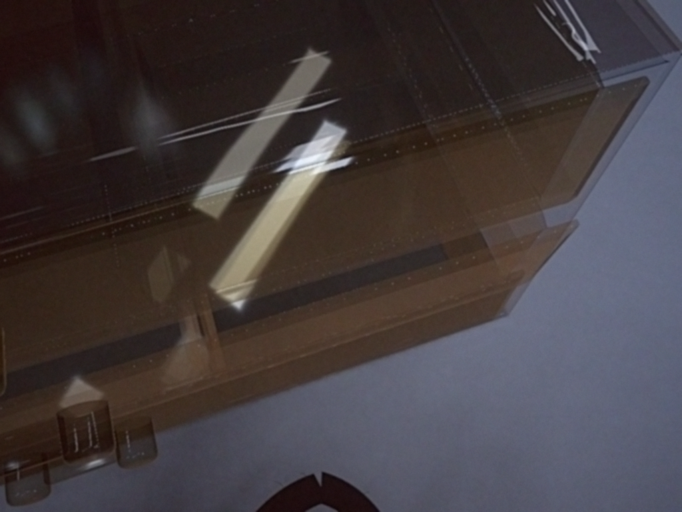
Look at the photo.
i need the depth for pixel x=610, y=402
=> Around 16.2 cm.
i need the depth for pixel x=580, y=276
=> Around 17.8 cm.
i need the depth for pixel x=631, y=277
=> Around 17.8 cm.
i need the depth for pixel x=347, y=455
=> Around 15.7 cm.
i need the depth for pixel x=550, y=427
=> Around 15.9 cm.
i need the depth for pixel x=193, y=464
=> Around 15.7 cm.
